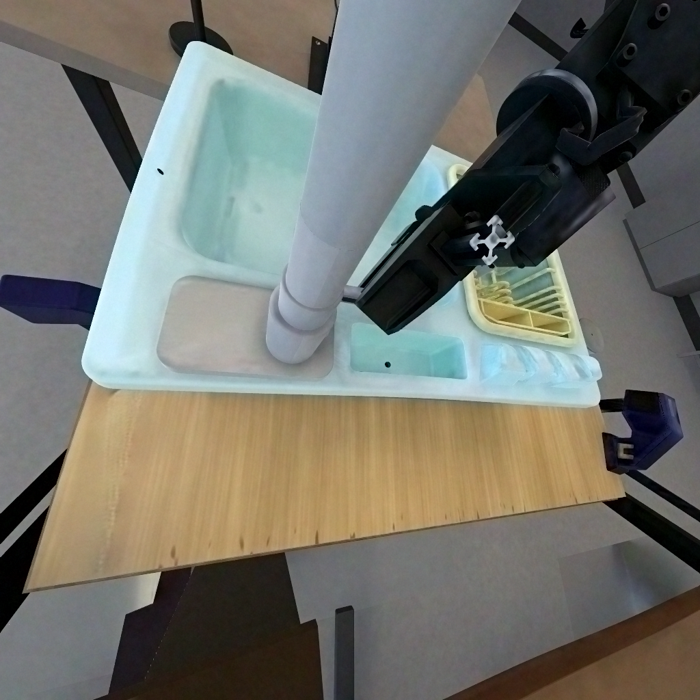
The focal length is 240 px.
(1) distance camera the yellow dish rack seen at x=493, y=319
Solution: ~20.3 cm
(2) How far from the camera would you say the toy faucet spout seen at x=396, y=63 is?
Solution: ~2.7 cm
(3) What is the depth value of the surface at x=367, y=394?
Solution: ~16.0 cm
(4) Can you tell if the surface at x=545, y=286 is closer to the camera than the surface at x=365, y=367?
Solution: no
(5) I want to know how far the surface at x=193, y=89 is from the camera.
Solution: ~17.3 cm
(6) What's the camera's distance to the surface at x=547, y=161?
Solution: ~9.6 cm
